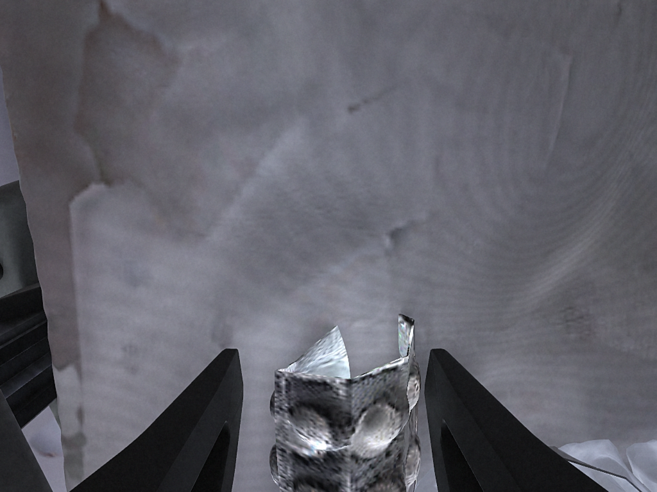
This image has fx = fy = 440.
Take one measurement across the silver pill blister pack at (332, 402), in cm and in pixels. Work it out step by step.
Physical size ≈ 3.2 cm
Opposite edges: (270, 402), (418, 402)
Apparent size = 418 - 270 = 148 px
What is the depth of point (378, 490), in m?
0.090
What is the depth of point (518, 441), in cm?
6.3
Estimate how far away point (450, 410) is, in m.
0.081
